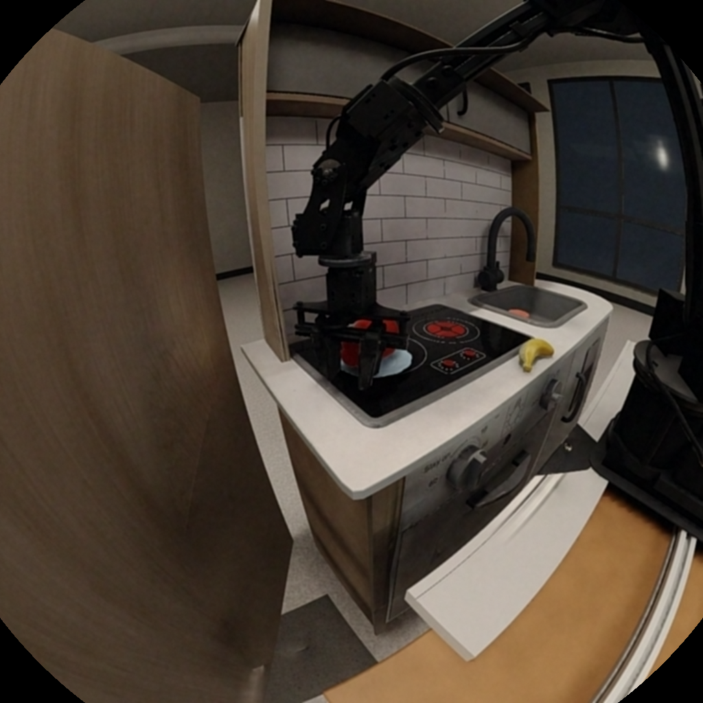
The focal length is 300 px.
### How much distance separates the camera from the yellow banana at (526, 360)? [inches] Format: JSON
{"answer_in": 11.4}

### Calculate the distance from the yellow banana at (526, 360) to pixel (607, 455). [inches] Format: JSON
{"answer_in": 5.4}

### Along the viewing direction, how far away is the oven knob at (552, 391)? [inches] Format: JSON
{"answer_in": 11.9}

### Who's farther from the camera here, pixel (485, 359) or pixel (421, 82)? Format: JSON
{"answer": "pixel (485, 359)"}

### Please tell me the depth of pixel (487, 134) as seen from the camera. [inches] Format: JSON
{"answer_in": 16.2}

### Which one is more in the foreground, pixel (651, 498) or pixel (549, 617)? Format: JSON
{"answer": "pixel (549, 617)"}

